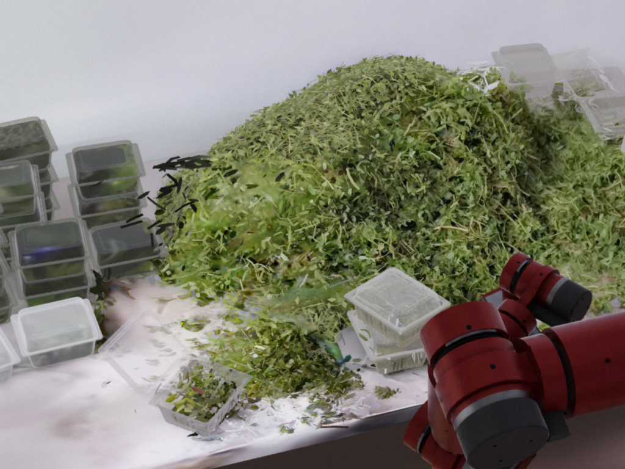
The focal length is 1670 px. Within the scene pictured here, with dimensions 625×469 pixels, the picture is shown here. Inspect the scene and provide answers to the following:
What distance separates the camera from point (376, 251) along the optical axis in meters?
2.756

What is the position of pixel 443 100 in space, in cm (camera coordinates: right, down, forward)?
(22.6, -23.2, 288.1)

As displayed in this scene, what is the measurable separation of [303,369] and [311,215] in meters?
0.292

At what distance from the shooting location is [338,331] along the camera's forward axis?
270.7 centimetres

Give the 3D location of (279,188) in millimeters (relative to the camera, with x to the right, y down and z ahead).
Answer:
(-54, -76, 2764)

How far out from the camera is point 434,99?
2.878 metres

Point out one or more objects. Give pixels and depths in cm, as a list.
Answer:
- filled closed container [112,164]: 289.9 cm

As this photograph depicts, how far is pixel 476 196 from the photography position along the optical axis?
2.843 metres

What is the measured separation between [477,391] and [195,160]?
1.044 m

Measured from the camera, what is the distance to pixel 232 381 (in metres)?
2.573

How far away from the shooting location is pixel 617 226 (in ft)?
9.322

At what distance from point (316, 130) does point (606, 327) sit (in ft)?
3.329

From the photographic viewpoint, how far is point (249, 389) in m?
2.589

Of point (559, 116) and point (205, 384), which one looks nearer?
point (205, 384)

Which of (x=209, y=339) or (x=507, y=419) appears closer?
(x=507, y=419)

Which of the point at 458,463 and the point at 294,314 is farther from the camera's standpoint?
the point at 294,314

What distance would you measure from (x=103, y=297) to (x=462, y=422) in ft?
3.533

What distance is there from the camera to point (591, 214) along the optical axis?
2.920 meters
